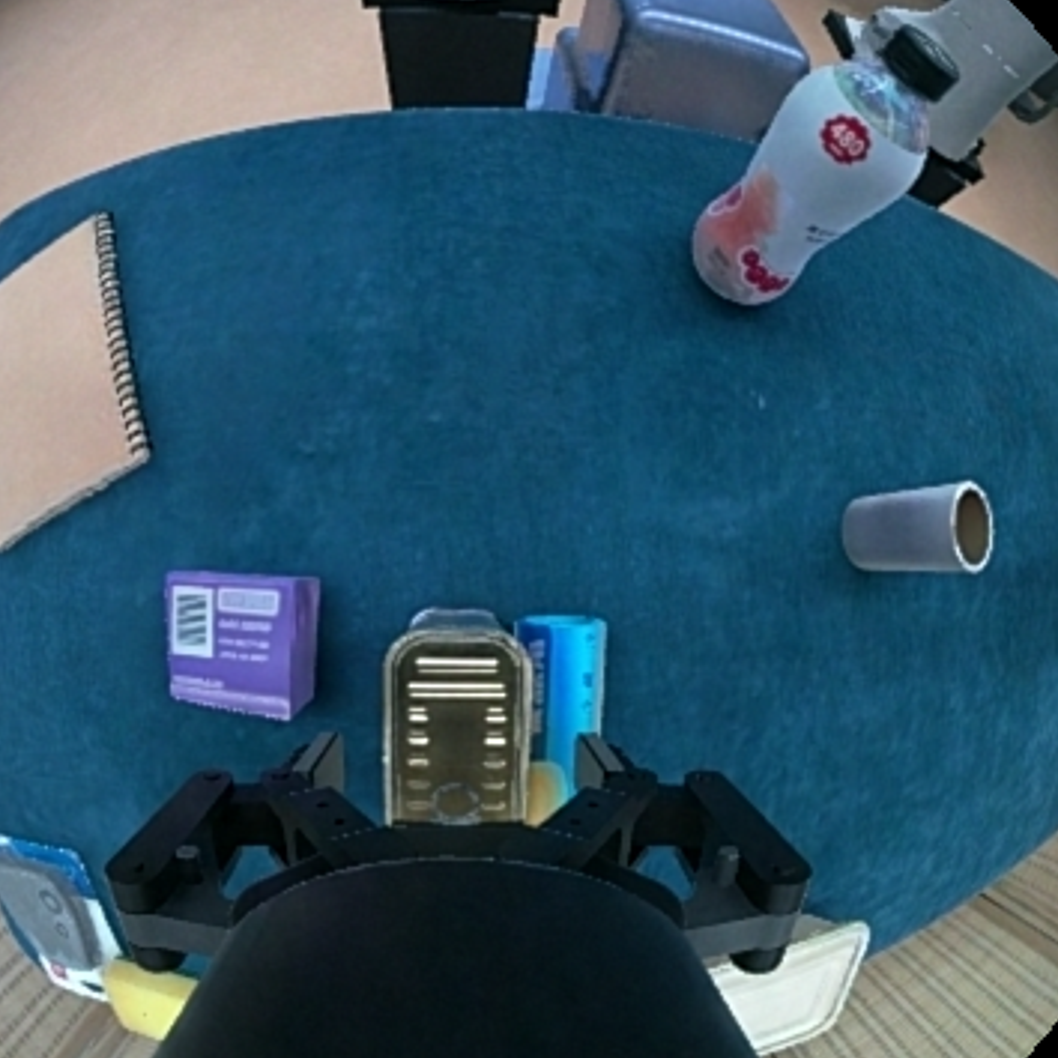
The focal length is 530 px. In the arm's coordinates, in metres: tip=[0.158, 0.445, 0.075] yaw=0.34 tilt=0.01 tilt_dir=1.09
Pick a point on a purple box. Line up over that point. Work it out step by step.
Purple box: at (273, 638)
Spot straight below the gripper: (458, 745)
Gap right in the image ≈ -0.085 m
Gap up in the image ≈ 0.033 m
Image right, in the arm's axes = (cos(yaw), sin(yaw)) = (cos(0.34), sin(0.34)) = (0.943, 0.333)
Image up, in the arm's axes = (-sin(yaw), cos(yaw)) = (-0.333, 0.943)
Move = gap right × image right + gap up × image up = -0.085 × (0.943, 0.333) + 0.033 × (-0.333, 0.943) = (-0.091, 0.003) m
New position = tip + move = (0.158, 0.445) + (-0.091, 0.003) = (0.067, 0.448) m
Length of the move = √((-0.091)² + 0.003²) = 0.091 m
Lined up before the move (within 0.02 m)? 0.091 ≥ 0.02, so no
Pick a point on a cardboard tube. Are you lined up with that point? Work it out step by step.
Cardboard tube: at (963, 524)
Spot straight below the gripper: (458, 745)
Gap right in the image ≈ 0.289 m
Gap up in the image ≈ 0.085 m
Image right, in the arm's axes = (cos(yaw), sin(yaw)) = (cos(0.34), sin(0.34)) = (0.943, 0.333)
Image up, in the arm's axes = (-sin(yaw), cos(yaw)) = (-0.333, 0.943)
Move = gap right × image right + gap up × image up = 0.289 × (0.943, 0.333) + 0.085 × (-0.333, 0.943) = (0.244, 0.176) m
New position = tip + move = (0.158, 0.445) + (0.244, 0.176) = (0.402, 0.621) m
Length of the move = √(0.244² + 0.176²) = 0.301 m
Lined up (within 0.02 m)? 0.301 ≥ 0.02, so no
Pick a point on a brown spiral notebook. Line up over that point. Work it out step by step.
Brown spiral notebook: at (88, 416)
Spot straight below the gripper: (458, 745)
Gap right in the image ≈ -0.231 m
Gap up in the image ≈ 0.156 m
Image right, in the arm's axes = (cos(yaw), sin(yaw)) = (cos(0.34), sin(0.34)) = (0.943, 0.333)
Image up, in the arm's axes = (-sin(yaw), cos(yaw)) = (-0.333, 0.943)
Move = gap right × image right + gap up × image up = -0.231 × (0.943, 0.333) + 0.156 × (-0.333, 0.943) = (-0.270, 0.070) m
New position = tip + move = (0.158, 0.445) + (-0.270, 0.070) = (-0.112, 0.515) m
Length of the move = √((-0.270)² + 0.070²) = 0.279 m
Lined up before the move (within 0.02 m)? 0.279 ≥ 0.02, so no
